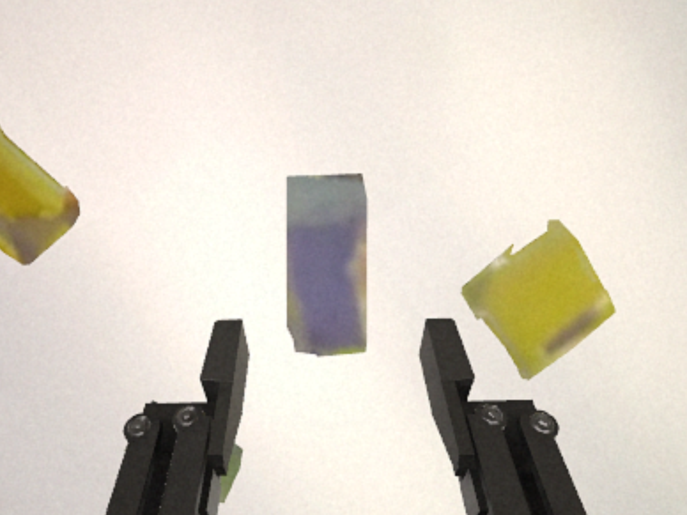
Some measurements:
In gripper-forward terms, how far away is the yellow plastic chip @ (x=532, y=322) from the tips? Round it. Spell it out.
Two centimetres.
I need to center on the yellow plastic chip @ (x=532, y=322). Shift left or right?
Right.
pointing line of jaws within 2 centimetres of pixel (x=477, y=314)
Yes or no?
No.
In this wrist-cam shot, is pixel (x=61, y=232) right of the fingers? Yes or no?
No.
